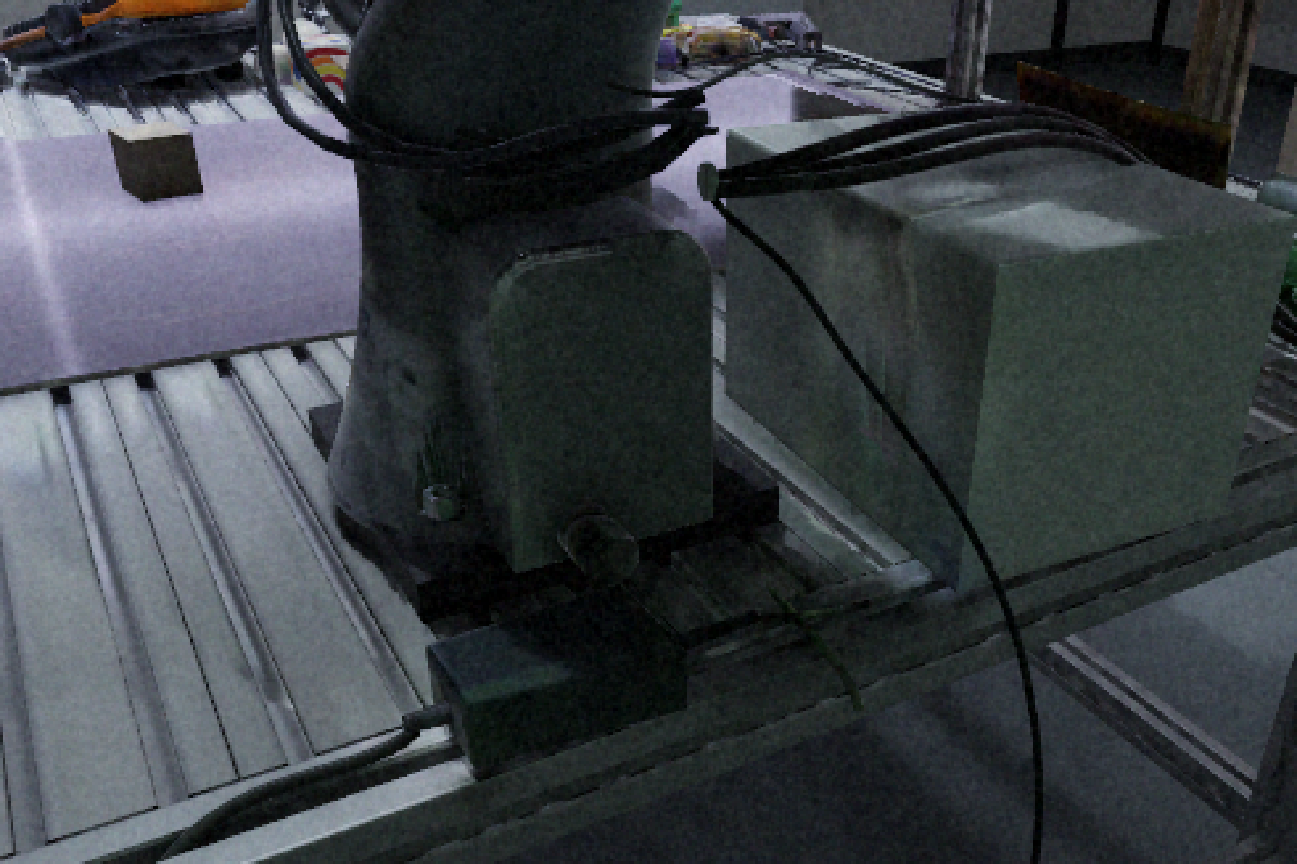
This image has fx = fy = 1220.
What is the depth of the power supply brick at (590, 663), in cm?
45.2
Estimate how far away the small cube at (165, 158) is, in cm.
99.1
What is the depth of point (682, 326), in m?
0.519
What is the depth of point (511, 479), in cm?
50.8
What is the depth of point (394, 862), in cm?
45.9
